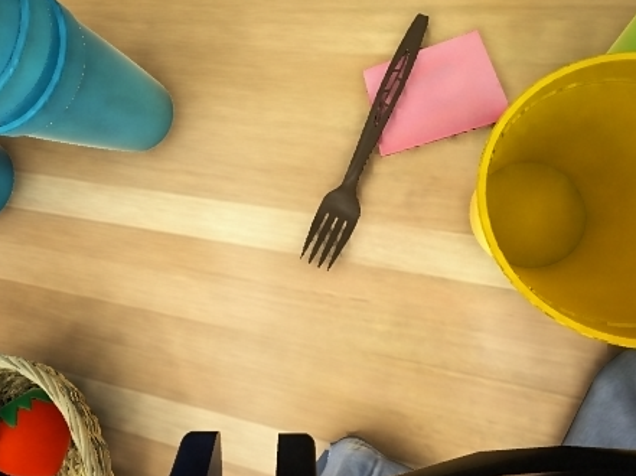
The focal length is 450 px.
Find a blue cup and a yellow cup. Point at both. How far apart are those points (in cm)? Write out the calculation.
Blue cup: pixel (18, 90), depth ≈ 18.9 cm
Yellow cup: pixel (628, 172), depth ≈ 19.6 cm
Offset across the image ≈ 26.3 cm
Depth offset = 19.6 - 18.9 = 0.7 cm
Total distance = sqrt(offset across the image^2 + depth offset^2) = sqrt(26.3^2 + 0.7^2) = 26.3 cm
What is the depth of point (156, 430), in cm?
28.9
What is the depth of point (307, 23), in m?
0.298
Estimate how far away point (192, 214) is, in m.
0.301
